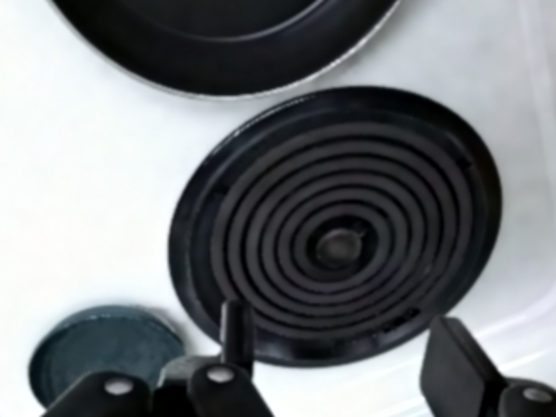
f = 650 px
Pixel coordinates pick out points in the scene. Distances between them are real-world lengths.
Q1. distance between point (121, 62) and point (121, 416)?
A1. approx 27.0 cm

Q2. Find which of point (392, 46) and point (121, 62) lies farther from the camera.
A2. That would be point (392, 46).

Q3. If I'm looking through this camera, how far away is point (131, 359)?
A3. It's about 50.9 cm away.

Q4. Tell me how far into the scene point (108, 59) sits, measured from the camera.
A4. About 34.0 cm from the camera.

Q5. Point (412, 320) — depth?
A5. Its depth is about 54.7 cm.

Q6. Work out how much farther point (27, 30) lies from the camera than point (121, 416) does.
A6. Around 27.0 cm, I think.

